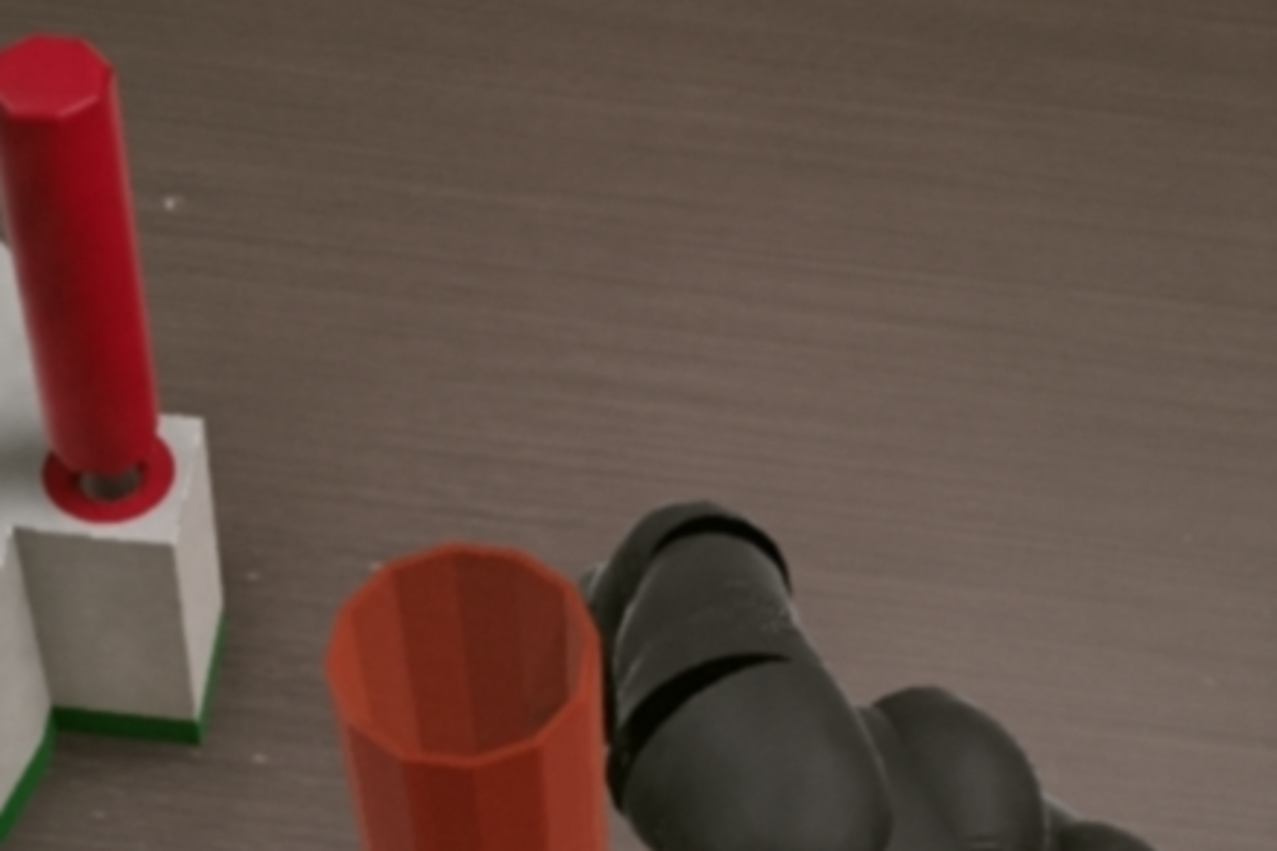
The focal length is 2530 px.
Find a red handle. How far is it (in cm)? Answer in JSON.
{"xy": [92, 323], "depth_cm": 39.4}
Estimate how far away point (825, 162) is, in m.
0.577
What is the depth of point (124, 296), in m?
0.395
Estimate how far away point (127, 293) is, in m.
0.395
